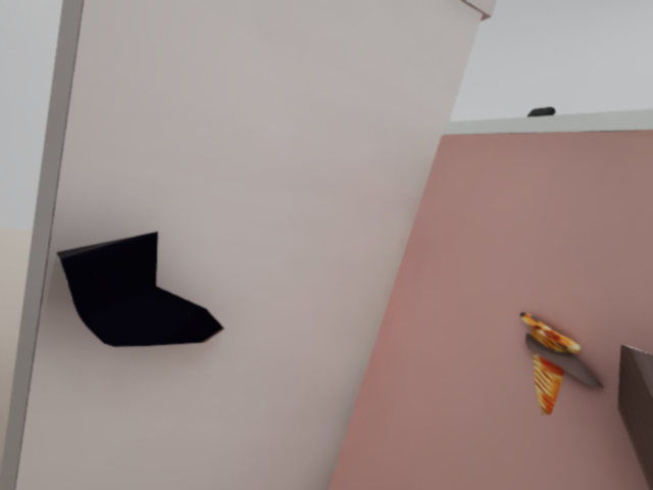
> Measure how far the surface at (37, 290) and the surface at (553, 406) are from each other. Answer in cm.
Just about 52.5 centimeters.
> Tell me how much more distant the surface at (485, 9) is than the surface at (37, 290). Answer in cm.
It's 10.8 centimeters deeper.
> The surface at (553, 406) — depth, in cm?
31.5 centimeters.
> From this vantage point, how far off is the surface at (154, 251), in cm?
42.1 centimeters from the camera.
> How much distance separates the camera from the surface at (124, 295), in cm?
41.1 centimeters.
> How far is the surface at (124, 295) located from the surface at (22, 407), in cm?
About 17.2 centimeters, straight-line.
